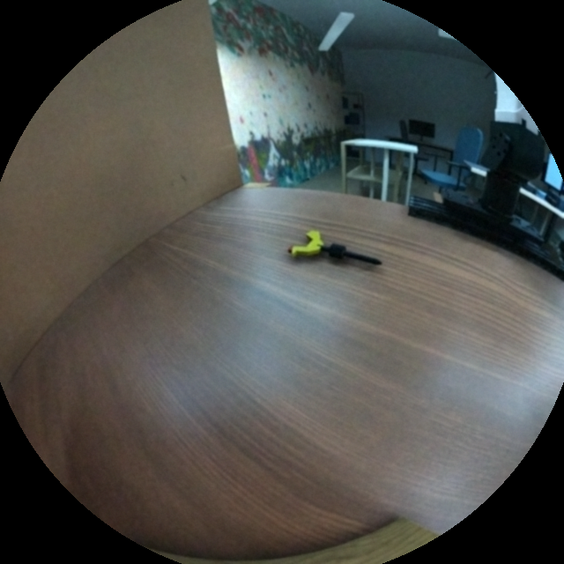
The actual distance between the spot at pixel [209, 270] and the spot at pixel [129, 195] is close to 9.2 inches.
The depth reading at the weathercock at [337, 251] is 7.7 inches.
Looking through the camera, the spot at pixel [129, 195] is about 10.5 inches away.
